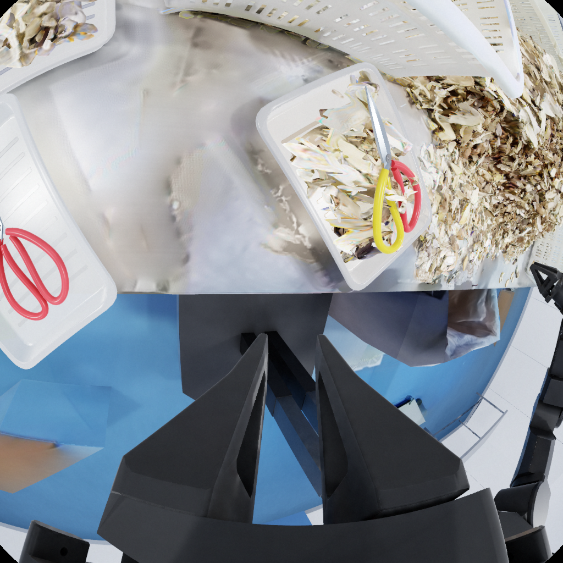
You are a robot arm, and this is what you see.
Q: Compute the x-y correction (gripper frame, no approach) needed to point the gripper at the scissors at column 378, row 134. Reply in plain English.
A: The gripper should go 0.085 m to the right and 0.088 m up.
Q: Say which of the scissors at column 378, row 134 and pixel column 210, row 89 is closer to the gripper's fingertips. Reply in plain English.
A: That's the scissors at column 378, row 134.
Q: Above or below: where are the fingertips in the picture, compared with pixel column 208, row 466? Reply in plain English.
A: In the picture, the fingertips are above pixel column 208, row 466.
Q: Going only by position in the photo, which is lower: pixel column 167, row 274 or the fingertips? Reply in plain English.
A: The fingertips are lower in the photo.
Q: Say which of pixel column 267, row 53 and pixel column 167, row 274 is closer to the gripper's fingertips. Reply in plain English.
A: That's pixel column 167, row 274.
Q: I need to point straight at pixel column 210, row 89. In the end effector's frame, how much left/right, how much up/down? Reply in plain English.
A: The alignment correction needed for pixel column 210, row 89 in the end effector's frame is 0.084 m to the left and 0.136 m up.
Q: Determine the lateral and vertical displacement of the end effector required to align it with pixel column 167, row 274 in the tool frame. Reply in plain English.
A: In the gripper frame, pointing the fingers straight at pixel column 167, row 274 calls for a shift of 0.133 m to the left and 0.056 m down.
